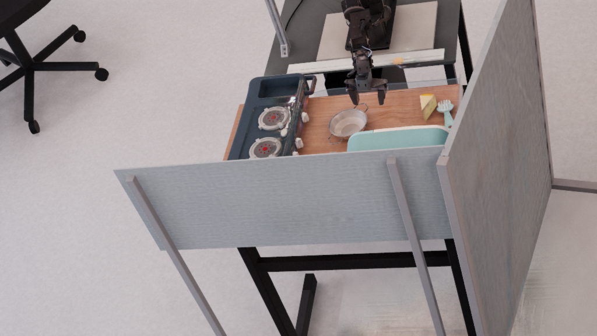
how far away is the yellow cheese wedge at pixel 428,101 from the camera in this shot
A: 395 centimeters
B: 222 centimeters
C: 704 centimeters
B: 222 centimeters
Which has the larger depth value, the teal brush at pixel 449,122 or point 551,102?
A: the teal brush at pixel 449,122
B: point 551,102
B: point 551,102
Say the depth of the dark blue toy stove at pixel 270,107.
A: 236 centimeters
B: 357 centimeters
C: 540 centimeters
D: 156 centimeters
A: 236 centimeters
